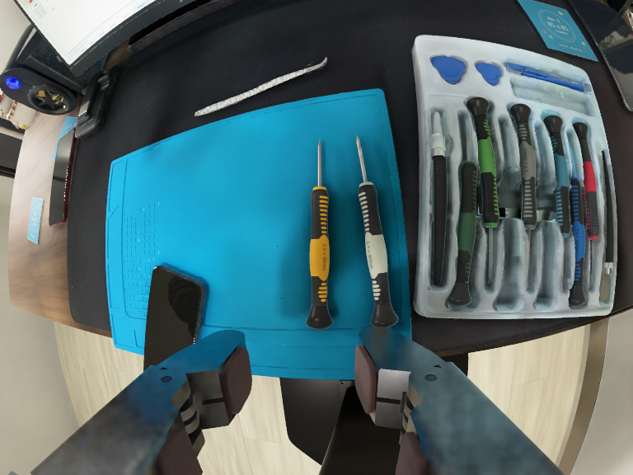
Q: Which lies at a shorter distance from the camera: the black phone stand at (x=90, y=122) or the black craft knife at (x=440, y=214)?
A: The black craft knife.
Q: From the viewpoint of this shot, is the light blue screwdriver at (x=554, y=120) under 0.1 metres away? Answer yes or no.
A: No.
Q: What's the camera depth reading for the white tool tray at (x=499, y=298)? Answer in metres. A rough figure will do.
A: 0.17 metres.
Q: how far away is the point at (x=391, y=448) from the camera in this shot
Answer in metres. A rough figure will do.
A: 0.36 metres.
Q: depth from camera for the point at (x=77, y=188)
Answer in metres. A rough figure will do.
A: 0.29 metres.
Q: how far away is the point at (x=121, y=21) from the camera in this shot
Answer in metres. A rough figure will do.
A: 0.17 metres.
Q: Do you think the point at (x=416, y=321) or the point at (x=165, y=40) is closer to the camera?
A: The point at (x=416, y=321).
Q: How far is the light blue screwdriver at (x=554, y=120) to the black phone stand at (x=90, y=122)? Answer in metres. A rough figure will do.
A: 0.55 metres.
